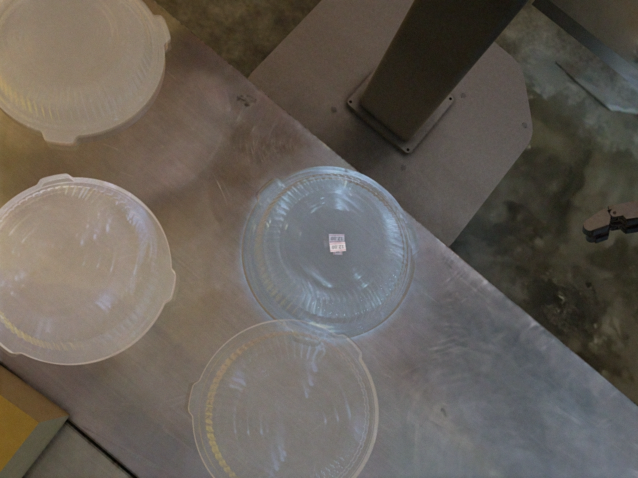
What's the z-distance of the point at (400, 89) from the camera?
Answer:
about 133.6 centimeters
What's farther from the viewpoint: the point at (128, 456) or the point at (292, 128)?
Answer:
the point at (292, 128)
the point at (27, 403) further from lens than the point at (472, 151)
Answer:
no
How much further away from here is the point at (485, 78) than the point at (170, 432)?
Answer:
about 68.3 centimeters
